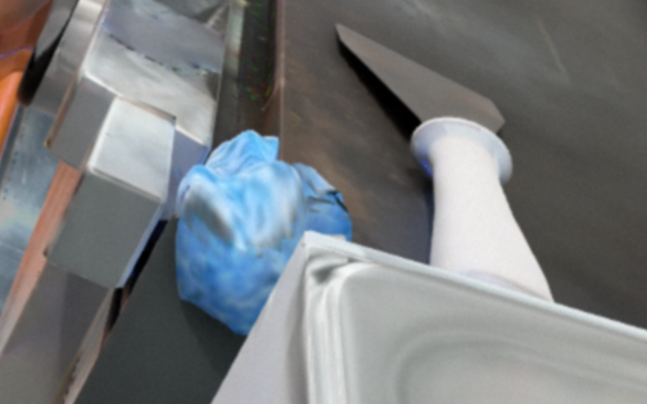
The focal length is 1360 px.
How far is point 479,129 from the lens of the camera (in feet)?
1.524

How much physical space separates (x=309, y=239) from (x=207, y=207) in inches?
1.87

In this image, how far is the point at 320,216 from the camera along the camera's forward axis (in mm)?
348

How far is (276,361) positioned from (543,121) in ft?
1.246

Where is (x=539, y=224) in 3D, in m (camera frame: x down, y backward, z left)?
(0.008, -0.501, -0.079)

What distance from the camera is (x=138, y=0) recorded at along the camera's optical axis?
0.442 metres

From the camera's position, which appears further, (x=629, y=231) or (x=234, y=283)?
(x=629, y=231)

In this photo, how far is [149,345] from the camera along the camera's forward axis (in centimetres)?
33.9

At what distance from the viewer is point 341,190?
17.15 inches

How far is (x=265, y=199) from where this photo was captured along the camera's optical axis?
1.063ft

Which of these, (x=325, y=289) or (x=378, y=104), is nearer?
(x=325, y=289)

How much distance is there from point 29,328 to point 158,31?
0.102 meters

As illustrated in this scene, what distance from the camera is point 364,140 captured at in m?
0.485

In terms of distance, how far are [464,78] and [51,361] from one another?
27.4 cm

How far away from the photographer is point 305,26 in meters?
0.562

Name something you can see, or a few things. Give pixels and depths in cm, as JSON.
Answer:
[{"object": "white handled griddle scraper", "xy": [476, 230], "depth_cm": 39.6}]

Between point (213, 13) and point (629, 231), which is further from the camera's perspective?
point (629, 231)

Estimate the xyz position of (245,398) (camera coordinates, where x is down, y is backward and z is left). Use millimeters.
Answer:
(40, -272, 16)
